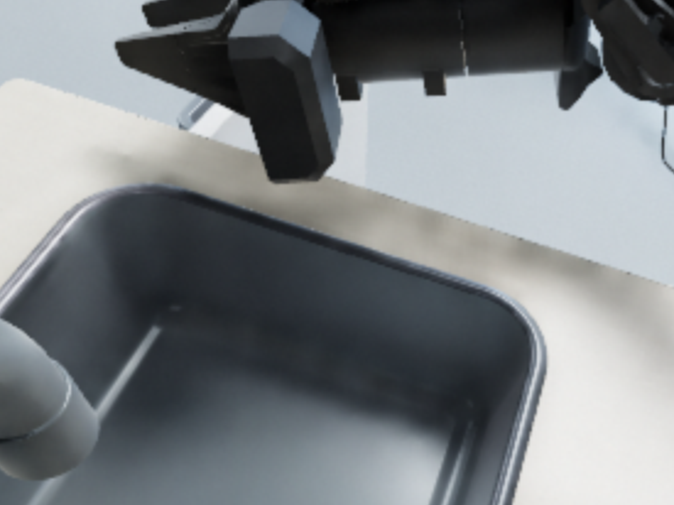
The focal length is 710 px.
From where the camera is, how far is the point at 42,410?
141 mm

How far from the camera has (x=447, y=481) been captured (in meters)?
0.352

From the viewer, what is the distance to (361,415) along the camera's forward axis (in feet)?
1.245

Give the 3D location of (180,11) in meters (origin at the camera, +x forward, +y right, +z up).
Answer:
(0.397, -0.067, 0.114)

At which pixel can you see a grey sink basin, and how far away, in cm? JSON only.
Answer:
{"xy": [312, 459], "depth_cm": 36.4}

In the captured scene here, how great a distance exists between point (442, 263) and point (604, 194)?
2.991 ft

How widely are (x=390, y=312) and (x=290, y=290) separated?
54 millimetres

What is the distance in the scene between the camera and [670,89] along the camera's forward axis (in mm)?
306

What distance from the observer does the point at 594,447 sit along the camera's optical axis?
282mm

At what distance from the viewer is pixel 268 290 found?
0.390 meters

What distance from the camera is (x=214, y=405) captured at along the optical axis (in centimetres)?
38.6

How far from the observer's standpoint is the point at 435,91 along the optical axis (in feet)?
1.157

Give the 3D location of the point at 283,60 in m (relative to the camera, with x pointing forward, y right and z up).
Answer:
(0.281, -0.014, 0.067)
